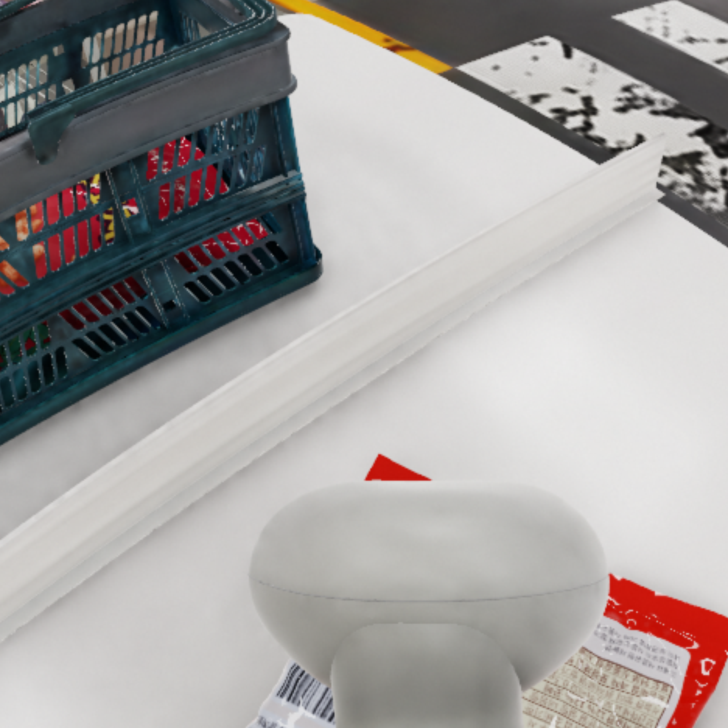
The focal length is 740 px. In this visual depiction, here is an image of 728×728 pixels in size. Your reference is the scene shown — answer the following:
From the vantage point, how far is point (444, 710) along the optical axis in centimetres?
9.3

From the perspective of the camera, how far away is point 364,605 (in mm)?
94

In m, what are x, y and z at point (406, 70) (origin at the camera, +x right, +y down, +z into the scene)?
(0.032, -0.252, 0.599)

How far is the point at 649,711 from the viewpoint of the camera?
9.21 inches

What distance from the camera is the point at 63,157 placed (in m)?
0.297

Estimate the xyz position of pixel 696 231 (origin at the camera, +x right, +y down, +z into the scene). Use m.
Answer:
(0.211, -0.090, 0.438)

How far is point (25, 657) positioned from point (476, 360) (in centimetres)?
26.8

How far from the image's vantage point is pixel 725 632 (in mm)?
257

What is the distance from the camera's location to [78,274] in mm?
339

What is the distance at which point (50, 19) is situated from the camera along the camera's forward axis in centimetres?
41.3

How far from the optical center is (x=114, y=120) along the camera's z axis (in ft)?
0.982

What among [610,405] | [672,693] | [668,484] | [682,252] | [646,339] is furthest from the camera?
[682,252]

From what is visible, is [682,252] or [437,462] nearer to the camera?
[437,462]

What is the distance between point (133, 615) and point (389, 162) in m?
0.343

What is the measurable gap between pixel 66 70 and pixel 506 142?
31.1 centimetres

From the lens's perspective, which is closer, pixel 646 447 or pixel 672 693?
pixel 672 693

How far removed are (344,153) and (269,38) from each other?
20.7cm
